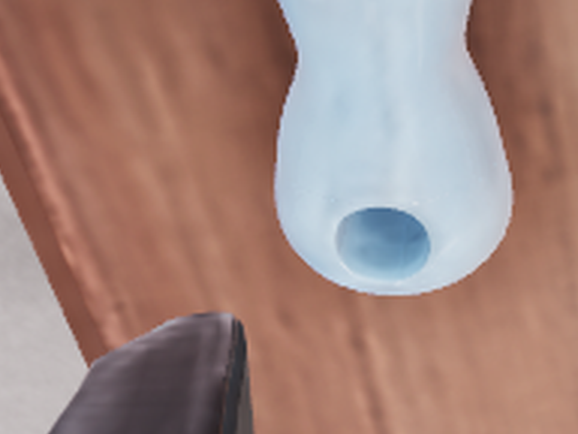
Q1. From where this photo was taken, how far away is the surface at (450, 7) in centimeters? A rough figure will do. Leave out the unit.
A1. 13

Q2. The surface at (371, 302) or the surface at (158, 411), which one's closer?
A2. surface at (158, 411)

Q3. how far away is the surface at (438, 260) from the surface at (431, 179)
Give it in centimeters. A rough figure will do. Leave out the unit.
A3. 1

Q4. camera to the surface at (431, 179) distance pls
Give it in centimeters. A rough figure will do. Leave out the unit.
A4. 14

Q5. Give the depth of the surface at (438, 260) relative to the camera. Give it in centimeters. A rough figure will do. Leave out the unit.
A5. 15

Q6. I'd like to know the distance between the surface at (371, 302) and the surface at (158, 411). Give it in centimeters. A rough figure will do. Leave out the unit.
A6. 7

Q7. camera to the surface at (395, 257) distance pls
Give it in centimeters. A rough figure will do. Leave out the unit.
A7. 15

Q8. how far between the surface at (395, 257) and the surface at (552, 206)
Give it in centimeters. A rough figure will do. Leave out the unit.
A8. 2

